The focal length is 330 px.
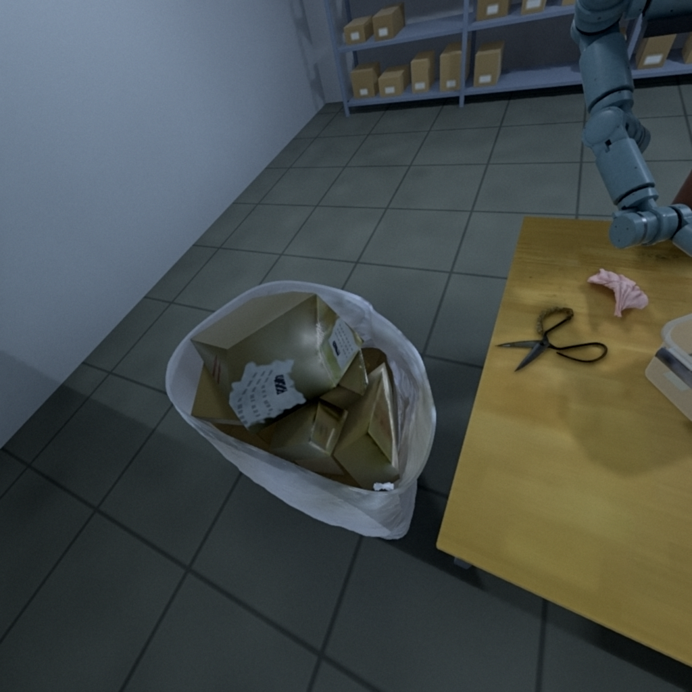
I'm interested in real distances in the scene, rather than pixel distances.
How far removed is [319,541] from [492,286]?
4.907 feet

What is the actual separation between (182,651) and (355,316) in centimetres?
132.3

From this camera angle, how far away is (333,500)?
2.107 ft

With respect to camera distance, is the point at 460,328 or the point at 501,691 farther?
the point at 460,328

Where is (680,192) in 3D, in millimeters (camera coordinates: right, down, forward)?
(913, -418, 908)

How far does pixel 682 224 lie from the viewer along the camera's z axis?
0.603m

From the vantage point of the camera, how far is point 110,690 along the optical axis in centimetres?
113.2

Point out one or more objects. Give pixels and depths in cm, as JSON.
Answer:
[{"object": "small brown parcel", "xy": [294, 435], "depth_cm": 65.4}, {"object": "dark scissors", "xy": [542, 342], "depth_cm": 71.1}, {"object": "large brown parcel", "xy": [288, 347], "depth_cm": 62.5}, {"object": "pink cloth", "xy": [624, 288], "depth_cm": 70.0}, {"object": "brown cardboard box", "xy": [369, 432], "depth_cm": 61.5}]

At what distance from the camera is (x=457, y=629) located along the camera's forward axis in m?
1.032

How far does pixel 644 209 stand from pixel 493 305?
1.123 m

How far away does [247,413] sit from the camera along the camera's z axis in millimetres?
665

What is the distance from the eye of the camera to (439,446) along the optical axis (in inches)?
53.89

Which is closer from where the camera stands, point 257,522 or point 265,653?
point 265,653

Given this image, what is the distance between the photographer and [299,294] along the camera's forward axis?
0.649 m

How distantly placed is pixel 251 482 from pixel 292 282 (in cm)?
102.7

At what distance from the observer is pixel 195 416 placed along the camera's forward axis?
0.759 meters

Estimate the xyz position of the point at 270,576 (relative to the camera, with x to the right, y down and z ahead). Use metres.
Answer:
(-0.278, 0.850, 1.227)

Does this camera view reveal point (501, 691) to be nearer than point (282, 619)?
Yes
